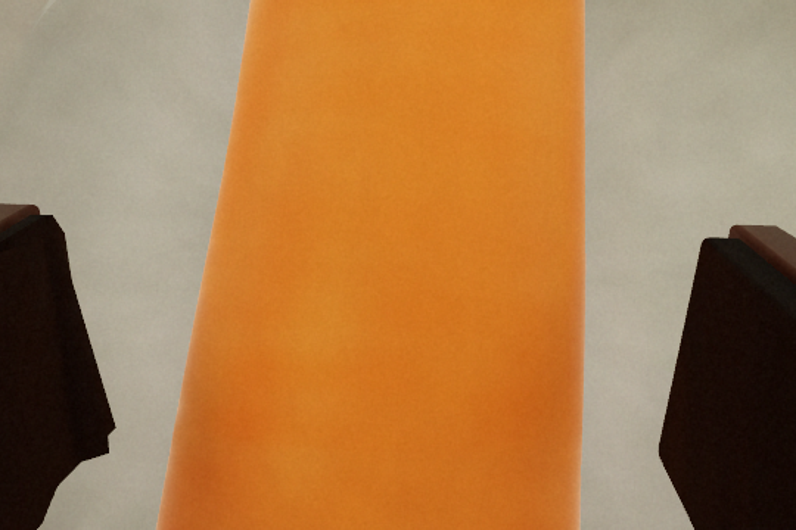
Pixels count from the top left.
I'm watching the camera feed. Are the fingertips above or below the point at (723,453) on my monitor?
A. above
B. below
A
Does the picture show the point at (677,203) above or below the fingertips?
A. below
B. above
B
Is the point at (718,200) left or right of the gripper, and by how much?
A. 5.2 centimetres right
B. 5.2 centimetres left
A
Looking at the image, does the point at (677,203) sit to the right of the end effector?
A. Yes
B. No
A
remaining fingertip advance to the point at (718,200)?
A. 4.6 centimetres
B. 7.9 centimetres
A
